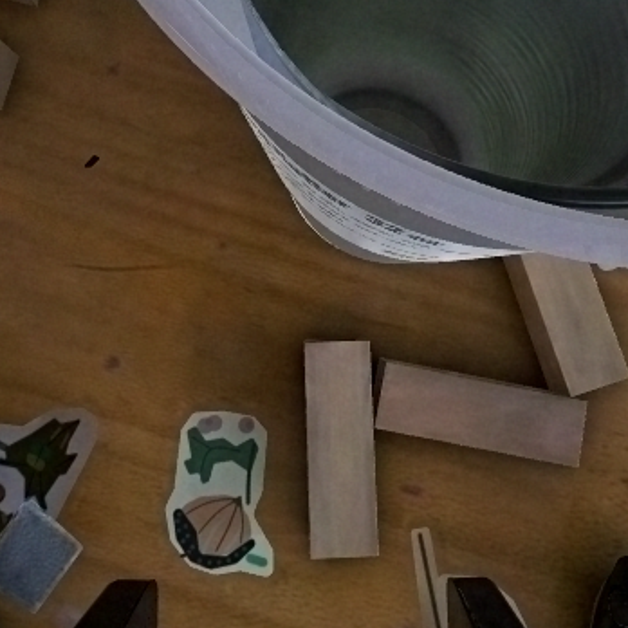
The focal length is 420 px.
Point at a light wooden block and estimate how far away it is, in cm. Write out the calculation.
Position in the image: (331, 509)
Opposite edges: (335, 337), (344, 557)
Size in the image = √((344 − 335)² + (557 − 337)²) = 220 px
Actual size ≈ 7.7 cm
Depth = focal length × actual size / size in the image = 420 × 7.7 / 220 = 14.7 cm
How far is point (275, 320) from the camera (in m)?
0.171
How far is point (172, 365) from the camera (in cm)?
16.9
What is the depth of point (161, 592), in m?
0.162
